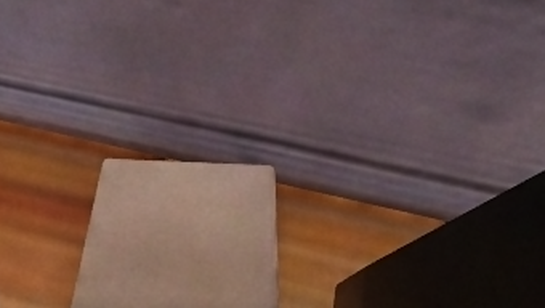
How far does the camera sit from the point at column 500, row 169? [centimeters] 12.1 cm
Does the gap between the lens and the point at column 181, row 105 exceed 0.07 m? Yes
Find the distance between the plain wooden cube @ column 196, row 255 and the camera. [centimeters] 8.0 cm
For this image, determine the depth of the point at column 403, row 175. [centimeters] 12.9 cm
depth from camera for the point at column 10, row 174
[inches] 5.2 in
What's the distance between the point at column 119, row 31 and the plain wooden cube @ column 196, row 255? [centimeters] 5.3 cm
